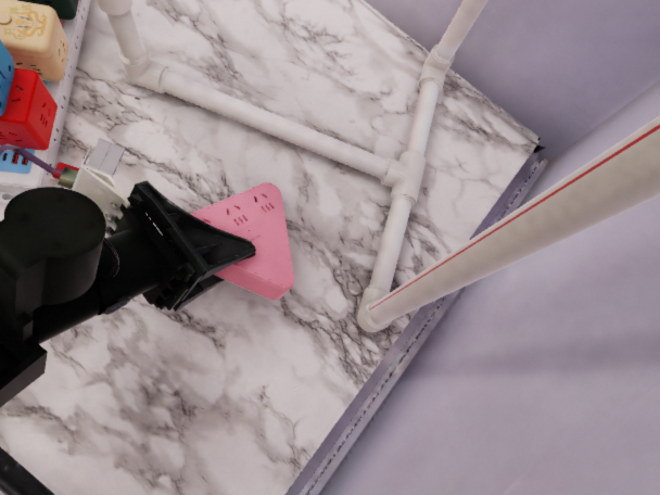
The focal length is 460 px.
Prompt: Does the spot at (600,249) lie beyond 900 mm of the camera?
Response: No.

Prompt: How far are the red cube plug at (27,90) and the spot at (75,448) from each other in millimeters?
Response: 359

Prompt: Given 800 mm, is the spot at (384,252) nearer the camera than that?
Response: Yes.

